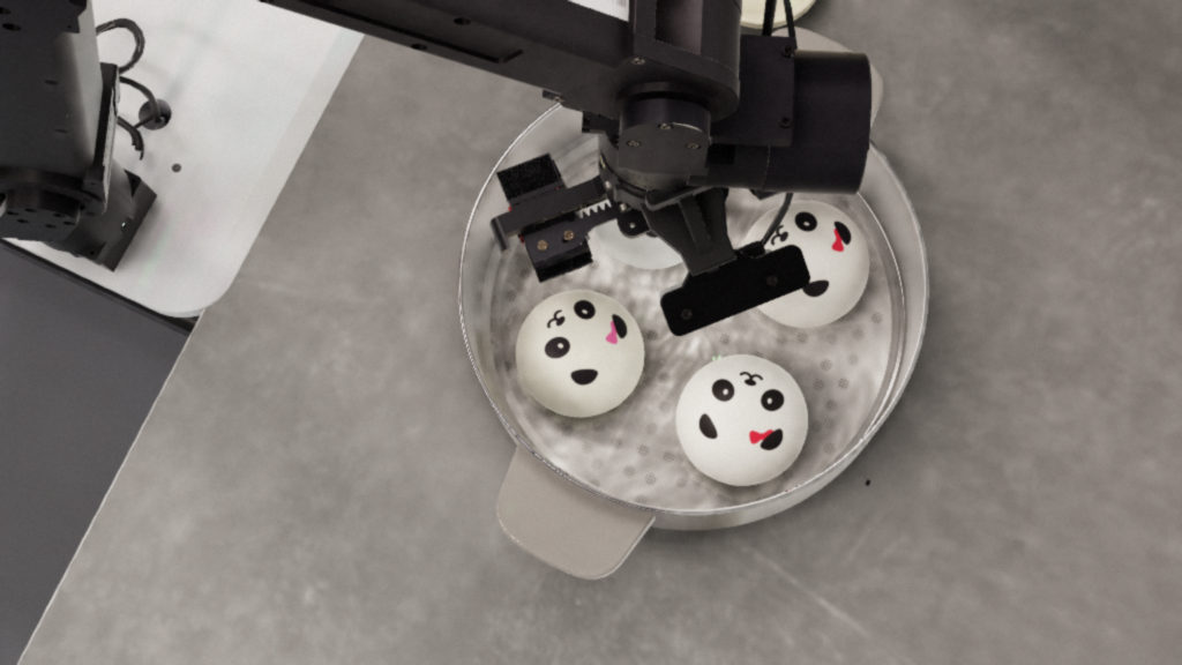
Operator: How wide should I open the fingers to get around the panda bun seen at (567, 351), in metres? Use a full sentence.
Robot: The panda bun seen at (567, 351) has a width of 0.07 meters.
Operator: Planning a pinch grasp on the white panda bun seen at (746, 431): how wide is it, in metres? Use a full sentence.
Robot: The white panda bun seen at (746, 431) is roughly 0.07 meters across.
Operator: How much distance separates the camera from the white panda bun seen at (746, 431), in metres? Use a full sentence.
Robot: Along the camera's viewing axis, the white panda bun seen at (746, 431) is 0.80 meters out.
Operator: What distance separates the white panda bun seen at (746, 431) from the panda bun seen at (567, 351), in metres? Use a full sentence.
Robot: The Euclidean distance from the white panda bun seen at (746, 431) to the panda bun seen at (567, 351) measures 0.10 meters.
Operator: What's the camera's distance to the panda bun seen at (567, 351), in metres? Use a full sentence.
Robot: The distance from the camera to the panda bun seen at (567, 351) is 0.82 meters.
